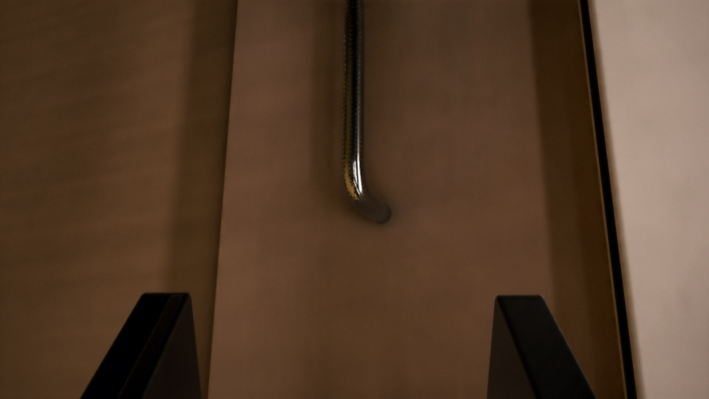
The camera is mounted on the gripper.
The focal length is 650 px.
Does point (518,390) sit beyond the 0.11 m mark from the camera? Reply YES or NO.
NO

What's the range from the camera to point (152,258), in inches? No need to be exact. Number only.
12

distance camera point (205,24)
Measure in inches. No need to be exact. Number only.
13

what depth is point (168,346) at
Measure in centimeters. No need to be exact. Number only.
9

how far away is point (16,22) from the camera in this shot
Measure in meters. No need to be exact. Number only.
0.40

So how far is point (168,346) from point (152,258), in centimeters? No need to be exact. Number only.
23

